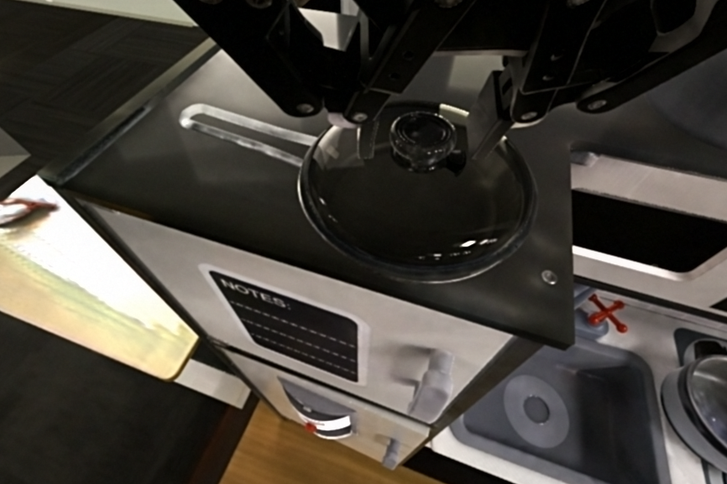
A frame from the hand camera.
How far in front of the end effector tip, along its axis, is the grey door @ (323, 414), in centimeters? Approx. 34.9 centimeters
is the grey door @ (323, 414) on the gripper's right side No
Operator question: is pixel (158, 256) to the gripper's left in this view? Yes
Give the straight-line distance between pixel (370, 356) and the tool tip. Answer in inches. Approx. 7.3 inches
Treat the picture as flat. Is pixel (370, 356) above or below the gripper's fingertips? Below
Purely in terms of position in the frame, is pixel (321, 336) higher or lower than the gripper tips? Lower
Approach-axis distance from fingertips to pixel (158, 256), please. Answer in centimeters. Approx. 12.2 centimeters
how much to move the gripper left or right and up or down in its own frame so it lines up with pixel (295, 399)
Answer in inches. 4.2 inches left; 7.7 inches down
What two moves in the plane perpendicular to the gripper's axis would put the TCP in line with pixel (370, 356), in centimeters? 1.9 centimeters left; 11.5 centimeters down
